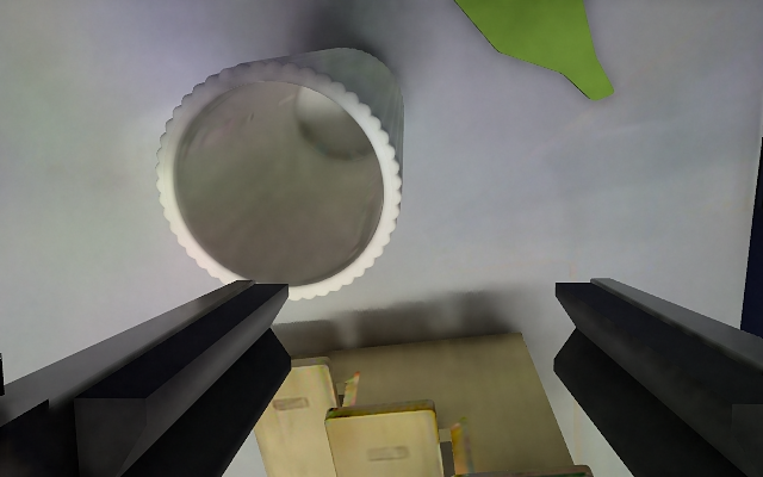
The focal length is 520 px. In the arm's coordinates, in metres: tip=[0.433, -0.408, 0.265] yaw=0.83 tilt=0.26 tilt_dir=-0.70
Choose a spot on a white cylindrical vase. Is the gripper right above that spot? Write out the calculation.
White cylindrical vase: pixel (320, 194)
Where the gripper would land: (410, 133)
Gap right in the image ≈ -0.047 m
Gap up in the image ≈ -0.015 m
Image right, in the arm's axes = (cos(yaw), sin(yaw)) = (cos(0.83), sin(0.83)) = (0.675, 0.738)
Image up, in the arm's axes = (-sin(yaw), cos(yaw)) = (-0.738, 0.675)
Move = gap right × image right + gap up × image up = -0.047 × (0.675, 0.738) + (-0.015) × (-0.738, 0.675) = (-0.021, -0.045) m
Target = tip + move = (0.433, -0.408) + (-0.021, -0.045) = (0.412, -0.453) m
Length of the move = √((-0.021)² + (-0.045)²) = 0.050 m
Lined up (within 0.02 m)? 0.050 ≥ 0.02, so no
